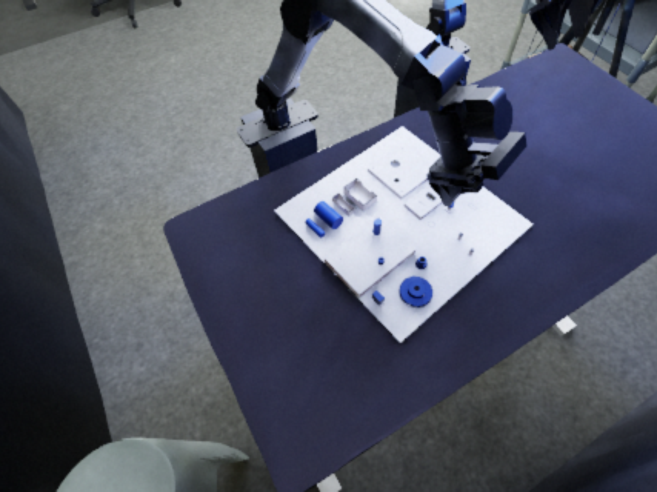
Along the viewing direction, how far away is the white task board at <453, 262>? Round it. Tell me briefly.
Depth: 80 centimeters.

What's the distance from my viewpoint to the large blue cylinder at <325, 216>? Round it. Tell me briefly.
Close to 83 centimeters.

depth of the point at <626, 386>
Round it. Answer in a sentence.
The camera is 156 centimeters from the point at <626, 386>.

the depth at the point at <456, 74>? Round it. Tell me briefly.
59 centimeters.

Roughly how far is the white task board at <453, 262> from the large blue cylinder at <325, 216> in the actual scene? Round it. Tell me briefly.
About 27 centimeters apart.

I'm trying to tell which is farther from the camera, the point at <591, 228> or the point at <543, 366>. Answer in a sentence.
The more distant is the point at <543, 366>.

